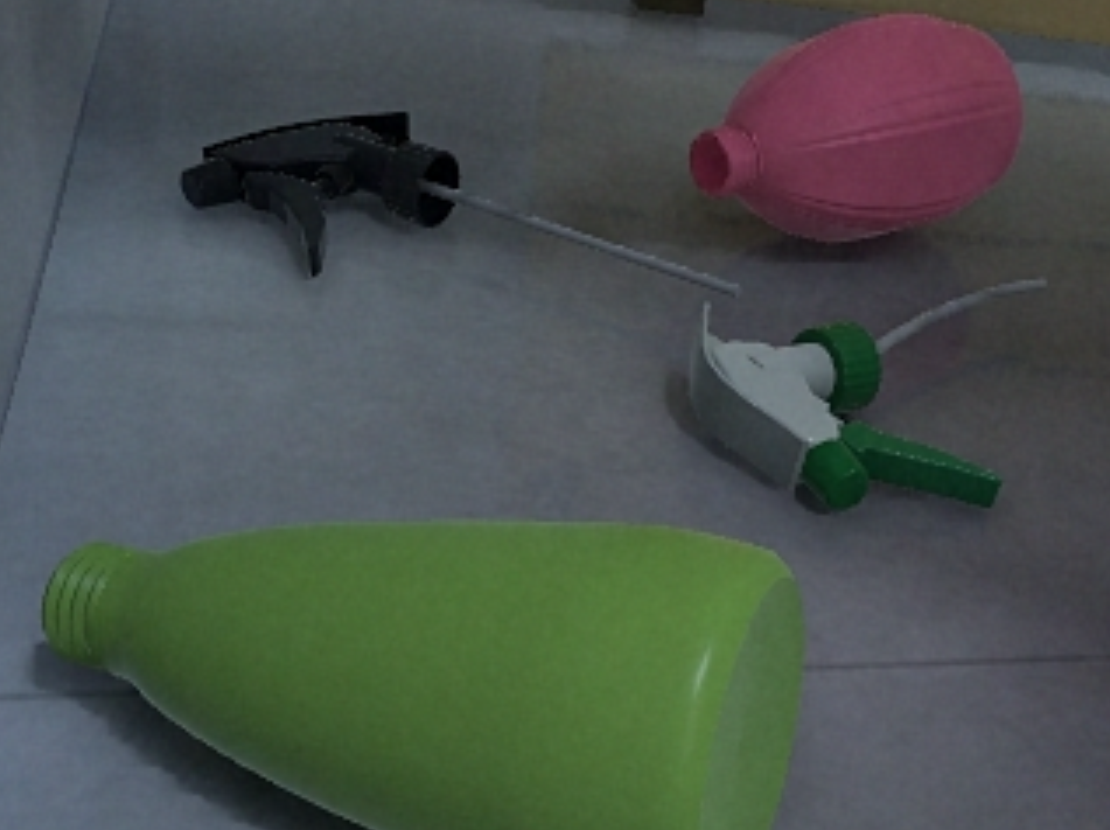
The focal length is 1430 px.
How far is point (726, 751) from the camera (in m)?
0.24
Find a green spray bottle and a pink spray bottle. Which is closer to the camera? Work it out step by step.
Green spray bottle: at (551, 663), depth ≈ 22.7 cm
Pink spray bottle: at (908, 85), depth ≈ 53.1 cm
Depths: 22.7 < 53.1
Answer: green spray bottle
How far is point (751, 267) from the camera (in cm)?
54.7
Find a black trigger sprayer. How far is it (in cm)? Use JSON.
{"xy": [316, 173], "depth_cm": 51.0}
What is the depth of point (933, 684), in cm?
34.4
